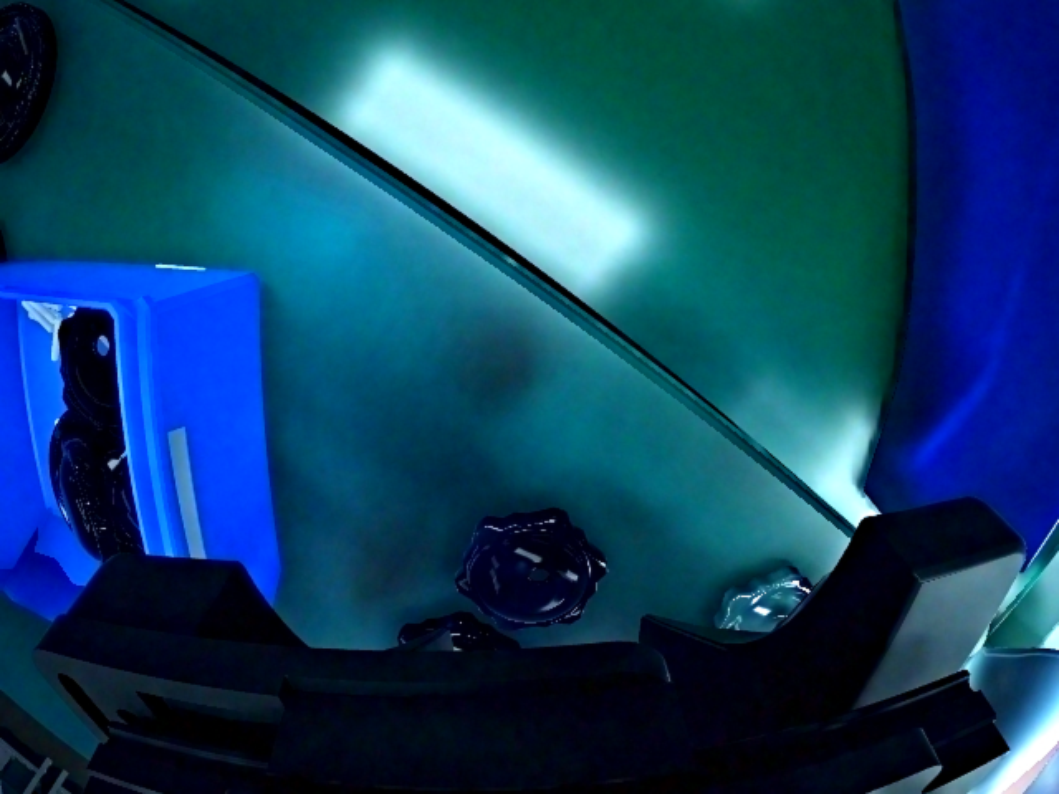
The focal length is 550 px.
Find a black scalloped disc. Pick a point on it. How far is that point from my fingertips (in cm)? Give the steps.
Where the fingertips would meet: at (546, 635), depth ≈ 15.0 cm
Black scalloped disc: at (527, 604), depth ≈ 16.5 cm
Ahead = object depth − fingertip depth = 16.5 − 15.0 = 1.5 cm
Right of the fingertips ≈ -0.6 cm
Down from the fingertips ≈ -0.4 cm
Total distance = √(ahead² + right² + down²) = √(1.5² + (-0.6)² + (-0.4)²) = 1.7 cm
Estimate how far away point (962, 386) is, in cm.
16.3
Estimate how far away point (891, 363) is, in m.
0.182
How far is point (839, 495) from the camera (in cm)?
19.9
